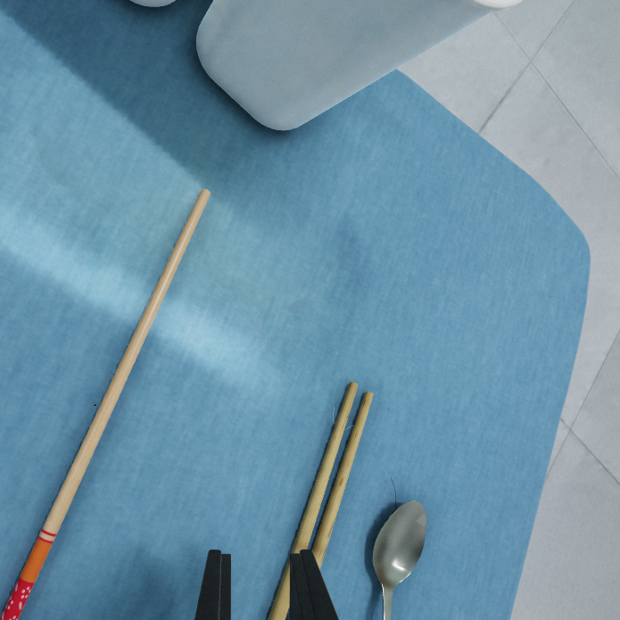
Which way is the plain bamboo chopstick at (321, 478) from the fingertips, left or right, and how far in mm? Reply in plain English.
The side-to-side move that centers the gripper on the plain bamboo chopstick at (321, 478) is 30 millimetres right.
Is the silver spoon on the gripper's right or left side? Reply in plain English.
To grasp the silver spoon, the jaws have to slide right.
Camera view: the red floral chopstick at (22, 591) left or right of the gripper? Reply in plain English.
To center on the red floral chopstick at (22, 591), the arm must translate left.
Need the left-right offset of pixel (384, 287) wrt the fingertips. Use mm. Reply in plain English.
The arm's lateral step to align the jaws with pixel (384, 287) is 65 millimetres right.
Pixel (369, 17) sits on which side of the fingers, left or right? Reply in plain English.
Pixel (369, 17) lies to the gripper's right.
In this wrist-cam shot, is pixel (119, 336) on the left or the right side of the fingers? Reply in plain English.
From the hand's current position, pixel (119, 336) is to the left.
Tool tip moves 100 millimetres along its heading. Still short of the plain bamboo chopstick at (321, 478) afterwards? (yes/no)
No
